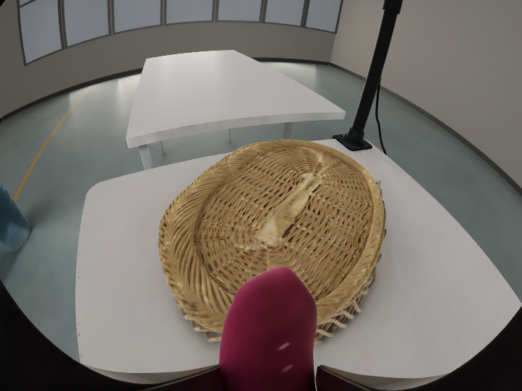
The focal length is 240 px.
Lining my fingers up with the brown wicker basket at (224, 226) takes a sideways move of 4.7 centimeters to the left.
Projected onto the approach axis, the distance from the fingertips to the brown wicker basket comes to 13.7 centimeters.
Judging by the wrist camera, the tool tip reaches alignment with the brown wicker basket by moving up.
